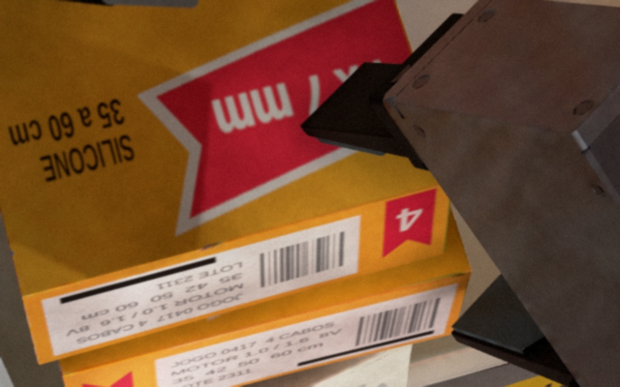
<question>Is point x=555, y=281 or is point x=92, y=107 the farther one from the camera? Reply in plain English.</question>
<answer>Of the pair point x=555, y=281 and point x=92, y=107, the one farther out is point x=92, y=107.</answer>
<question>From this vantage point, how far off is point x=49, y=155? Reply in plain English.</question>
<answer>Relative to the camera, point x=49, y=155 sits at a depth of 617 mm.</answer>
<question>How far are point x=235, y=172 and point x=555, y=281 from each other? Reply in plain English.</question>
<answer>From point x=235, y=172 to point x=555, y=281 it is 119 mm.</answer>
<question>Give me the range from the camera to point x=139, y=184. Reply in plain English.</question>
<answer>From the lens, point x=139, y=184 is about 612 mm away.</answer>
